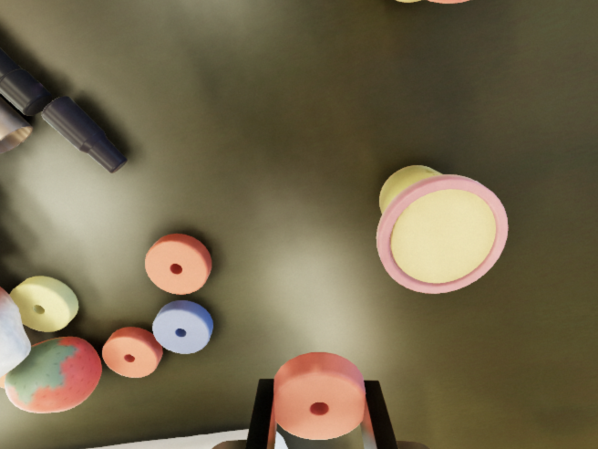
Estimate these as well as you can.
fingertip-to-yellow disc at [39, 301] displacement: left by 7 inches / up by 0 inches / forward by 3 inches
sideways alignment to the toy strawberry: left by 6 inches
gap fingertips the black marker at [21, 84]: 8 inches
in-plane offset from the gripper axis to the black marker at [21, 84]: left by 5 inches / up by 5 inches
